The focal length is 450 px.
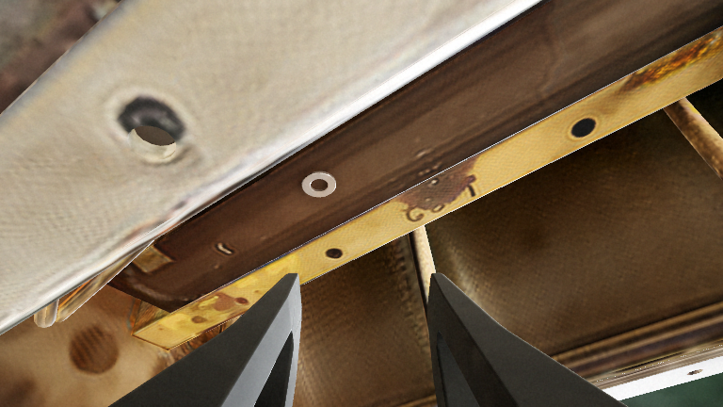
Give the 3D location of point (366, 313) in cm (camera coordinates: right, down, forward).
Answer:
(0.5, 10.4, 42.8)

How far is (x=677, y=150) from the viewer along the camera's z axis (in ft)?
1.13

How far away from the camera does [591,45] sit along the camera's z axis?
248mm

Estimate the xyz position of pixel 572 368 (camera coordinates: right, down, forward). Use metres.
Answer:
(0.141, 0.111, 0.301)

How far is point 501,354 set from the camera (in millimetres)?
71

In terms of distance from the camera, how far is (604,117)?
0.29 meters

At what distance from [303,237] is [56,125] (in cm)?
26.1

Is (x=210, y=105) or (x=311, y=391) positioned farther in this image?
(x=311, y=391)

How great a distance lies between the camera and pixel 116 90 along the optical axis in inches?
3.43

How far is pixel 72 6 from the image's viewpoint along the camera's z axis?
0.404ft

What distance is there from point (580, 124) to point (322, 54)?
0.26 metres

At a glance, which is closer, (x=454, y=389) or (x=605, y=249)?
(x=454, y=389)

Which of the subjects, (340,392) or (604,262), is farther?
(340,392)

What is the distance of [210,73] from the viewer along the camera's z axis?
87 mm

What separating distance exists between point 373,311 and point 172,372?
1.213 ft

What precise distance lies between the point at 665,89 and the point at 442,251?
212mm

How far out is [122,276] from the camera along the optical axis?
36.4 centimetres
